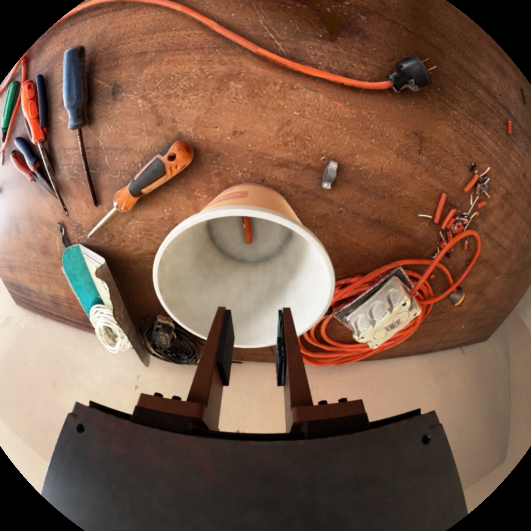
The side-to-side move that centers the gripper on point (66, 184) is 271 millimetres to the left.
Distance from the fingertips to point (416, 277): 302 millimetres.
Ignoring sideways offset, point (312, 186) is ahead of the fingertips along the tool axis by 147 millimetres.
The estimated depth of point (66, 184) from the camera is 204 millimetres.
The in-plane displacement between the gripper axis and point (312, 186) amounts to 58 millimetres to the right and 52 millimetres up.
